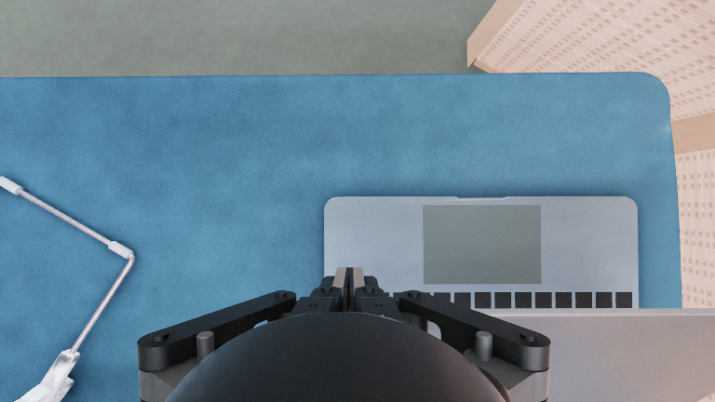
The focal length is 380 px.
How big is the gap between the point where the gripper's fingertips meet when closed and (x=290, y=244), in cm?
17.2

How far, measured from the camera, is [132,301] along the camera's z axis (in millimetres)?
354

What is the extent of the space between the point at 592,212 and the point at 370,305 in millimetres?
312

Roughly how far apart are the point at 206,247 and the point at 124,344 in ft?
0.388

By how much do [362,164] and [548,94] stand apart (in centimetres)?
19.1

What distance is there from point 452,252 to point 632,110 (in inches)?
8.75

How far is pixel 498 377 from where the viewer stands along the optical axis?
0.349 feet

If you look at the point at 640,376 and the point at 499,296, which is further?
the point at 499,296

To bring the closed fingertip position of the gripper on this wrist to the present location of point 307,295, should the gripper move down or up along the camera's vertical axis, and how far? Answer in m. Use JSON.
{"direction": "down", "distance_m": 0.043}

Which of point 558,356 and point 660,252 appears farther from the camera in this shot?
point 660,252

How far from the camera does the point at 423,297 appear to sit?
14.9 centimetres

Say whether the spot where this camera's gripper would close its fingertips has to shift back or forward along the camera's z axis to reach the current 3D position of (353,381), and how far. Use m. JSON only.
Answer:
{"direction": "back", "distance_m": 0.149}

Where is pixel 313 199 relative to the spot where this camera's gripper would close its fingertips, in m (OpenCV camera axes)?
(-0.038, -0.047, 0.162)

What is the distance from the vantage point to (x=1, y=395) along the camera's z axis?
13.82 inches

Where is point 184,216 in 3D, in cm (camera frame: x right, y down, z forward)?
(-16.3, 1.4, 35.5)

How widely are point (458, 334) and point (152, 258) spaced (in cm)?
32.1

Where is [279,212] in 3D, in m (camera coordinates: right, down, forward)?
(-0.074, 0.011, 0.357)

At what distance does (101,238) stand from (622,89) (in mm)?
511

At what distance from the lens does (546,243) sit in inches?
13.83

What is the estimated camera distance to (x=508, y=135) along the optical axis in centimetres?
36.1

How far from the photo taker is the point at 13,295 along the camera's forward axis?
1.156 feet

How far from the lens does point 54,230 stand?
35.4cm

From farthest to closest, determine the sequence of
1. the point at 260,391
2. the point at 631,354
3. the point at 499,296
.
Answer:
the point at 499,296
the point at 631,354
the point at 260,391

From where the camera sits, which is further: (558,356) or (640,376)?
(640,376)

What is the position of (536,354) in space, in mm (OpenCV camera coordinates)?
(51, 44, 108)

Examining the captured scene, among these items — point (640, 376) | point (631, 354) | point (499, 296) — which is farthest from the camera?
point (499, 296)

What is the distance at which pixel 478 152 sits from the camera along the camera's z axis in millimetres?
360
